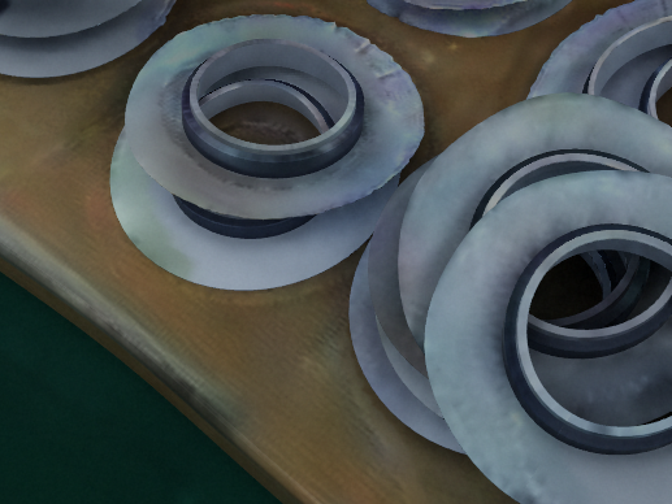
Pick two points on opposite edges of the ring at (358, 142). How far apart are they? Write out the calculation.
Physical span ≈ 11.3 cm
Edges: (125, 116), (423, 116)
Span in pixels = 423 − 125 = 298 px
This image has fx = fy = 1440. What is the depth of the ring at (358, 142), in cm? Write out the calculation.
Depth = focal length × physical span ÷ span in pixels = 1440 × 11.3 ÷ 298 = 54.6 cm
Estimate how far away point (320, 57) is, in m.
0.551
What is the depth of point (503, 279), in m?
0.438
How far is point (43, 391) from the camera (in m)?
0.546
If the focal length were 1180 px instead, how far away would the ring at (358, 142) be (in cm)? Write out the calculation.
Depth = focal length × physical span ÷ span in pixels = 1180 × 11.3 ÷ 298 = 44.7 cm
